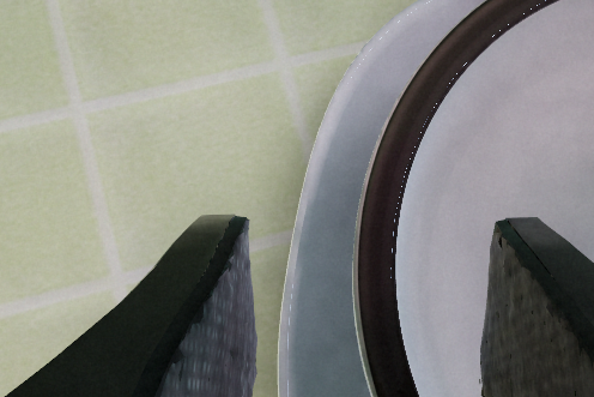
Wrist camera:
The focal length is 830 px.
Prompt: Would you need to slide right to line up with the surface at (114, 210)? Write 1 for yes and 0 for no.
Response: 0

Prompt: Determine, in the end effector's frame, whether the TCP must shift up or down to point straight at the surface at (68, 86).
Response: down

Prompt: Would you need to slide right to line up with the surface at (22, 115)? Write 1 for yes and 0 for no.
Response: 0

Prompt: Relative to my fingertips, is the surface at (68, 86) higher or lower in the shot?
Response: higher

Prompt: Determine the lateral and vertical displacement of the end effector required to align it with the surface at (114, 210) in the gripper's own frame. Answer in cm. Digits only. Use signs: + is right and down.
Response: -5.3, 3.1

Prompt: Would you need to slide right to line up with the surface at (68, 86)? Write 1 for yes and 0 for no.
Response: 0

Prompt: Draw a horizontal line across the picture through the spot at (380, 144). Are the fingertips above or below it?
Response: below

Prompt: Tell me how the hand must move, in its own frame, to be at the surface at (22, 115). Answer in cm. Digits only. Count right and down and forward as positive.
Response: -7.4, 1.5, 8.2

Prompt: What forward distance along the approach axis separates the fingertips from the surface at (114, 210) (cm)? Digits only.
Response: 6.9

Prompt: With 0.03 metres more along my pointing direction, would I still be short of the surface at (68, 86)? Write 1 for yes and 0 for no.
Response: 1

